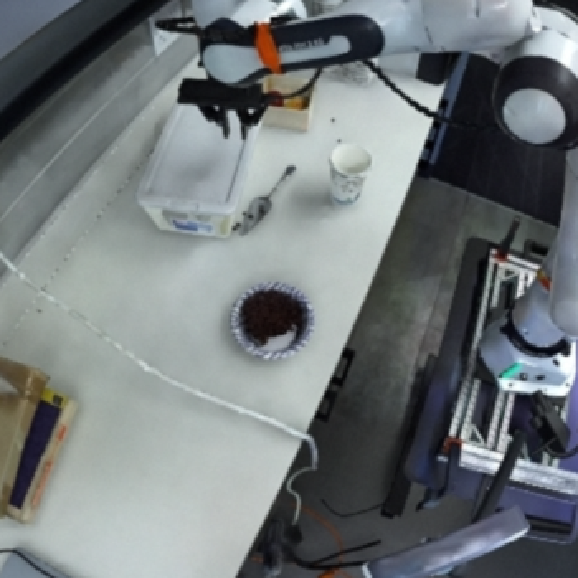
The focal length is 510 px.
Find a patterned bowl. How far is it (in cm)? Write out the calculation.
Pixel: (283, 347)
Edges: (229, 320), (315, 320)
Apparent span = 315 - 229 = 86 px
Physical span ≈ 15.2 cm
Depth = focal length · physical span / apparent span = 510 · 15.2 / 86 = 90.1 cm
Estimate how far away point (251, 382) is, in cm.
86.0
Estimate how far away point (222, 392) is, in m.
0.847
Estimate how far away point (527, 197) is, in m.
2.249
